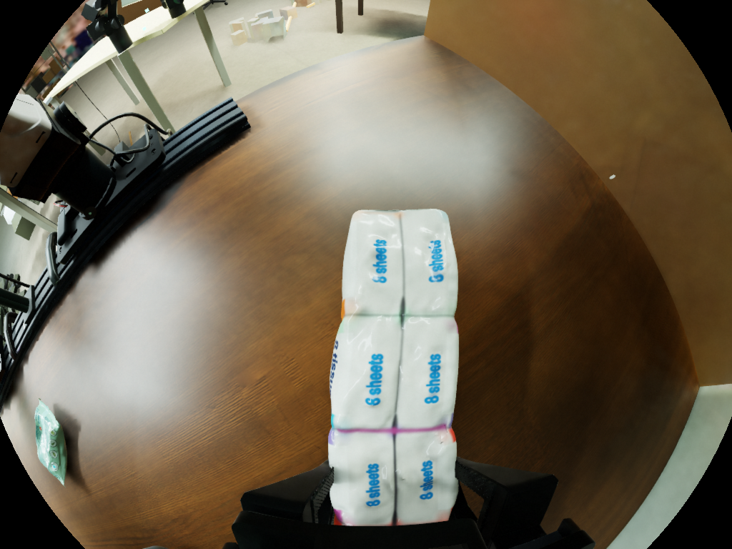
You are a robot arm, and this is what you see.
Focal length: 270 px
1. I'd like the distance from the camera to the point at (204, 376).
19.1 centimetres
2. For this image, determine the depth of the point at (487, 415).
18.7 centimetres
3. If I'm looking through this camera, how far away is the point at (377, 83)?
29.2 centimetres
